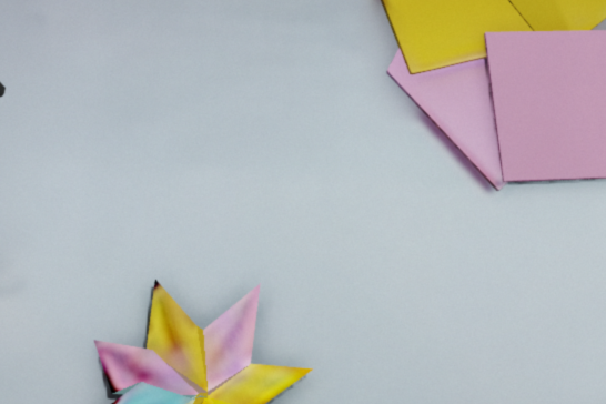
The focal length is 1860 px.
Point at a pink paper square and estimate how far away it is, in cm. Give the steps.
Location: (557, 110)
Edge pixels: (559, 31), (578, 178)
Span in the image = √((578 − 559)² + (178 − 31)²) = 148 px
Real span ≈ 7.2 cm
Distance = focal length × real span ÷ span in the image = 1860 × 7.2 ÷ 148 = 90.5 cm
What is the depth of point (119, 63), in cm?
84.0
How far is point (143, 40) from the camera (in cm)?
84.6
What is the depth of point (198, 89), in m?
0.841
